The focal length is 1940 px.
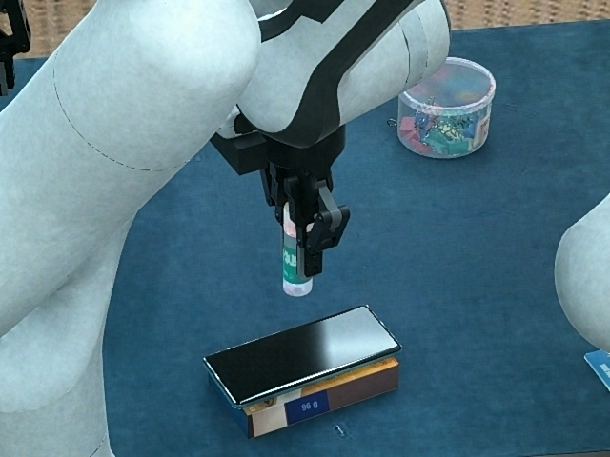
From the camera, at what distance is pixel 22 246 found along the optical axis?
126.7 cm

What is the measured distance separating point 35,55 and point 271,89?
4.963 ft

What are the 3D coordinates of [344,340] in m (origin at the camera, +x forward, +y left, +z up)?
(1.746, -0.036, -0.101)

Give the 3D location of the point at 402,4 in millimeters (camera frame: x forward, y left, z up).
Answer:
(1297, -65, 150)

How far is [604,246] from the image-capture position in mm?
1280

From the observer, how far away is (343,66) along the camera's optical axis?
4.432 ft

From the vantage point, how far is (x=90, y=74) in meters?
1.171

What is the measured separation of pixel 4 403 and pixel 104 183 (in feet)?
0.846

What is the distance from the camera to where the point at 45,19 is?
2.807 meters

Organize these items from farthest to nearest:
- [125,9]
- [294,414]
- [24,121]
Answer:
[294,414]
[24,121]
[125,9]

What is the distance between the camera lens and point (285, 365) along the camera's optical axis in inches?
67.71

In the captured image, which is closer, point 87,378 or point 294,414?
point 87,378

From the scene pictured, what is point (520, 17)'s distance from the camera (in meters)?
2.689

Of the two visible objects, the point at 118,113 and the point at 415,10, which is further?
the point at 415,10

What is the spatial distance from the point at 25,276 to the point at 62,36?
1.577 meters

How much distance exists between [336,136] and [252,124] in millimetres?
168

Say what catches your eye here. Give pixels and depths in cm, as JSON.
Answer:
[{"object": "smartphone", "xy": [344, 333], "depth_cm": 175.4}]

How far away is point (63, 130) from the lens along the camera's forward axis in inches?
47.34
